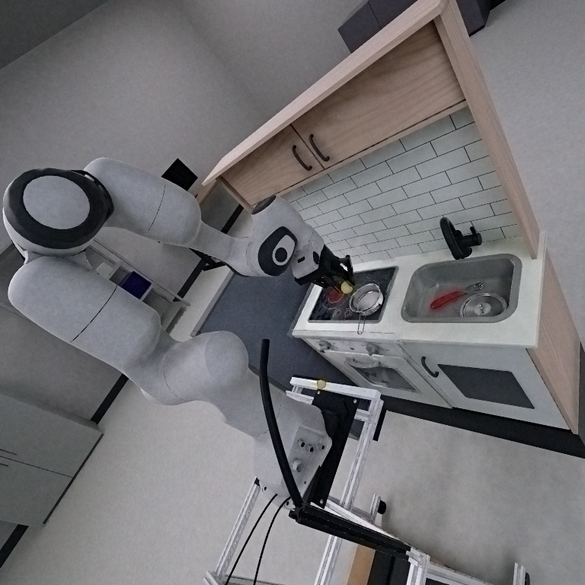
distance camera to the fork at pixel column 471, row 289 - 77.8 centimetres
the oven door at pixel column 362, row 366 depth estimate - 97.2 centimetres
closer one (the tap spout at pixel column 443, row 222, the silver pot at pixel column 358, row 304) - The tap spout
proximity winner the surface at column 535, row 139 vs the surface at column 282, row 363 - The surface at column 282, row 363
